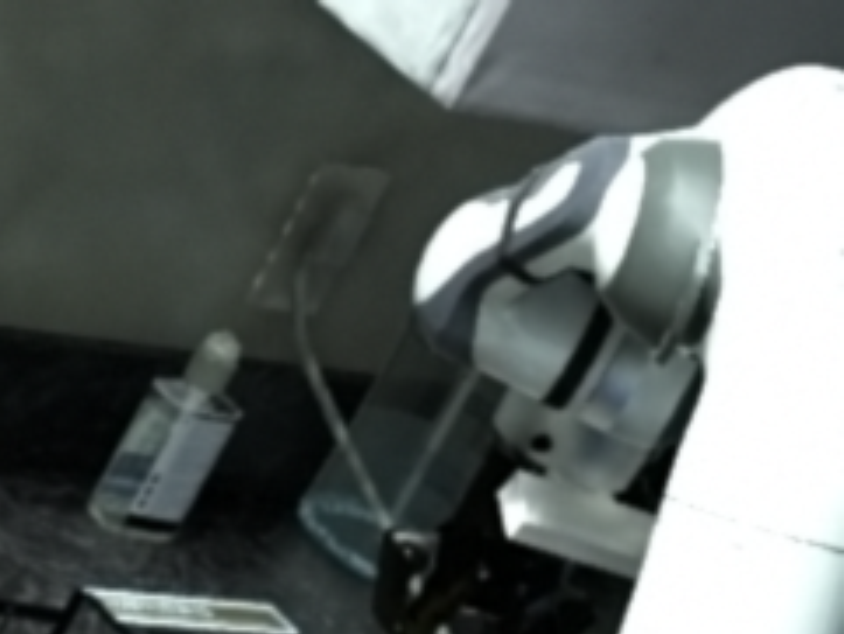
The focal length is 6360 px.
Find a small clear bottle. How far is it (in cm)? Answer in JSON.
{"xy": [162, 492], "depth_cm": 419.9}
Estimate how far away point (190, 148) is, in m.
4.176
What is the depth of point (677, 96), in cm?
385.9
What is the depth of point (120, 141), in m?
4.129
